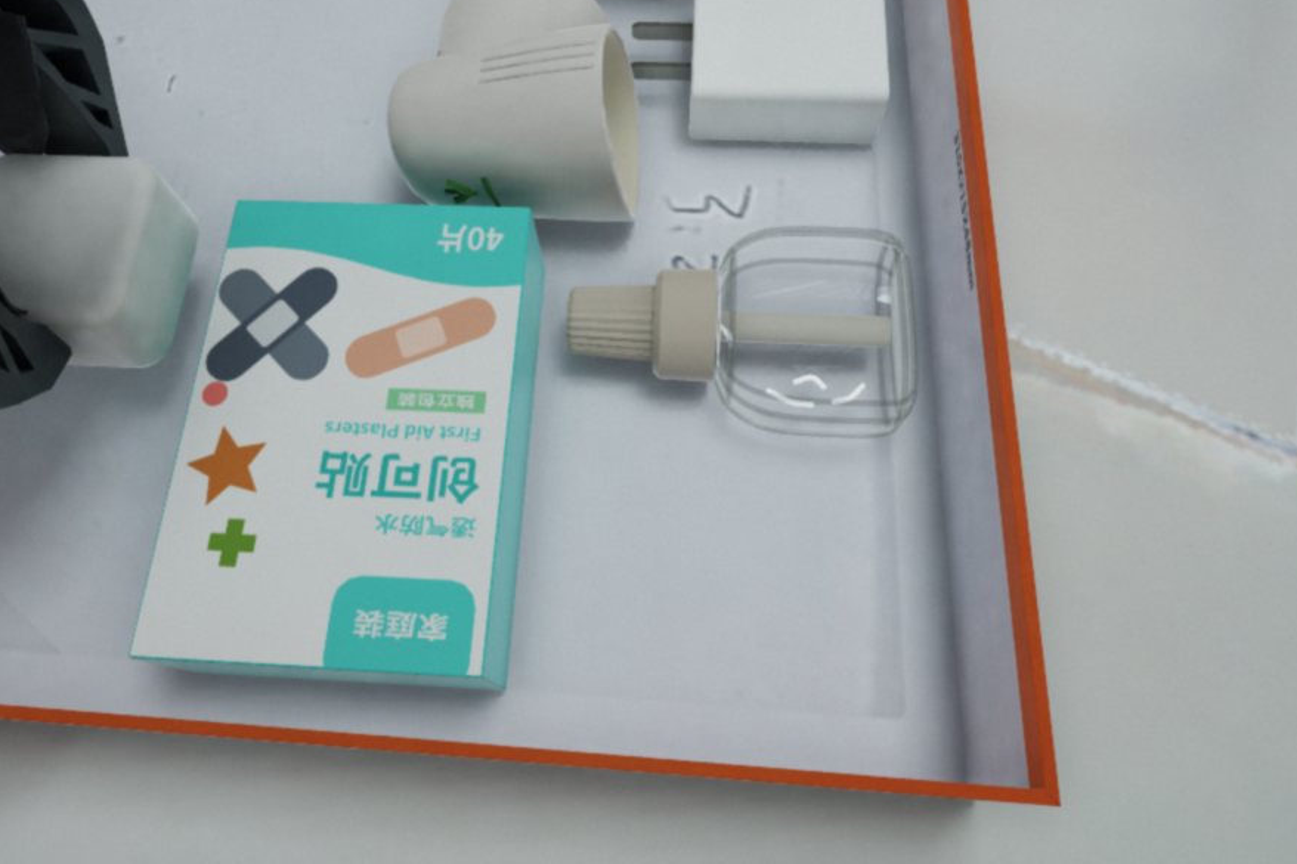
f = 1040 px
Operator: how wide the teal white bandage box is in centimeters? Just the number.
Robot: 7.0
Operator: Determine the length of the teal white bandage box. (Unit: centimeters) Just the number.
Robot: 9.9
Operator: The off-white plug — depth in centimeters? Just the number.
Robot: 22.0
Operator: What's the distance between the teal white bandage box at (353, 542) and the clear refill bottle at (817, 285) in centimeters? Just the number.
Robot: 10.8
